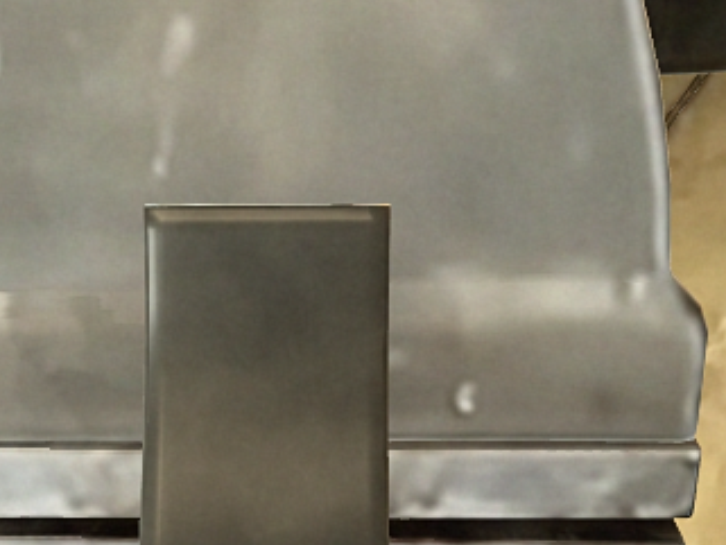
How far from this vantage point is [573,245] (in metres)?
0.22

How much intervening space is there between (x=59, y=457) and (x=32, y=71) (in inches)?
2.10

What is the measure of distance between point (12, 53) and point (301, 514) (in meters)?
0.10

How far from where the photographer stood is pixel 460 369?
0.719 ft

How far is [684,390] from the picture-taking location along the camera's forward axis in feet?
0.73

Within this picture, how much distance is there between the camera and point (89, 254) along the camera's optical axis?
0.22 m

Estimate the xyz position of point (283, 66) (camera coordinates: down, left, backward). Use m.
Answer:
(-0.028, 0.011, -0.216)

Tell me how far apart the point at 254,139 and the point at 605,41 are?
0.05 m

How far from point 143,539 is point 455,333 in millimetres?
88

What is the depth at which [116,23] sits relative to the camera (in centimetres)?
21.5

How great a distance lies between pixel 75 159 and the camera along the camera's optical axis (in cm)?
21.6

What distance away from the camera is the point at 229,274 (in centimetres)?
14.2

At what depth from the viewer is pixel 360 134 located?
0.22 meters

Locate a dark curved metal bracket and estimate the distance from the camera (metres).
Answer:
(301,428), 0.141 metres

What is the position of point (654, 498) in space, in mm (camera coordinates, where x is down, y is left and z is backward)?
(32, -40, -225)
